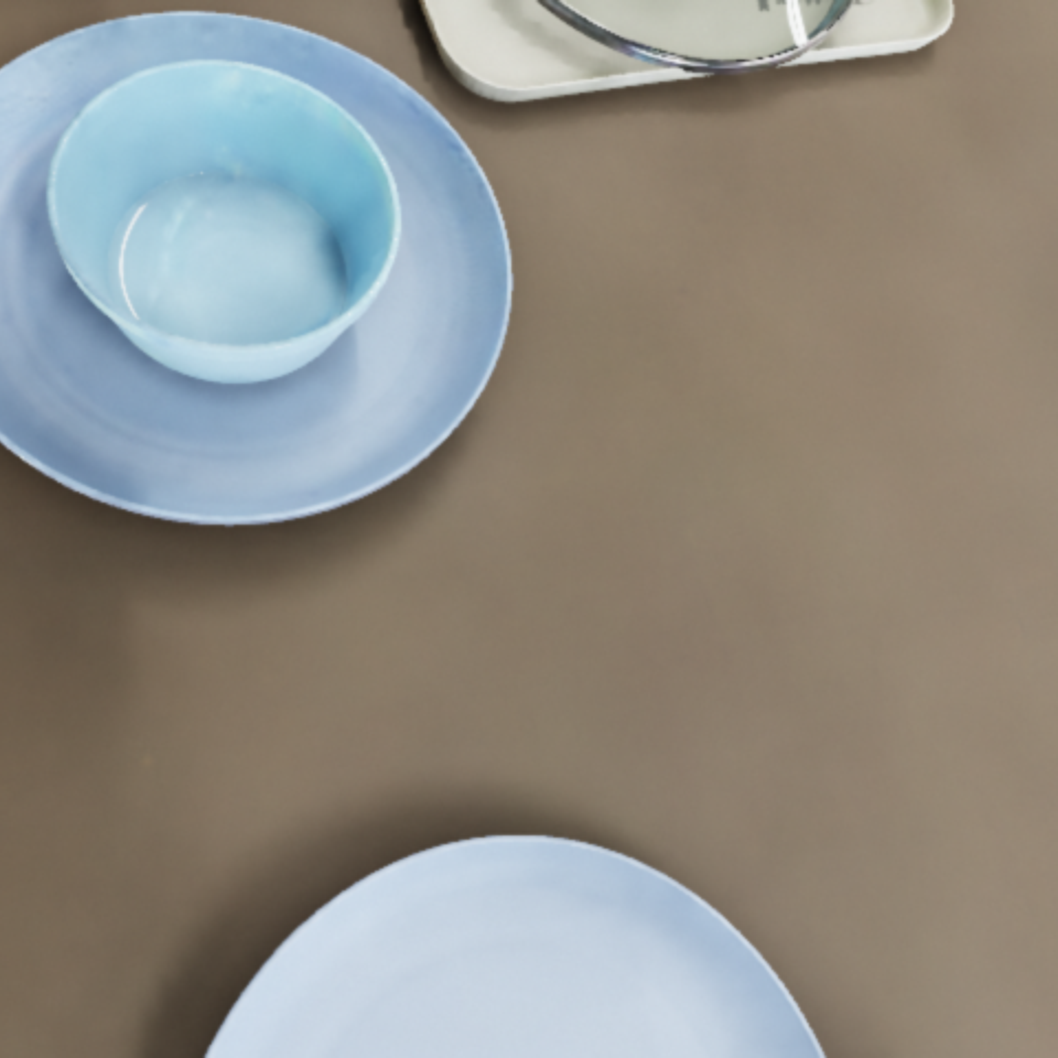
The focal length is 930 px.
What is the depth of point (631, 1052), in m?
0.319
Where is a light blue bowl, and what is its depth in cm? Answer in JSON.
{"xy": [258, 192], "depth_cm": 38.3}
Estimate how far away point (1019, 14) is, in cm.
54.8
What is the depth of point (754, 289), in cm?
44.3
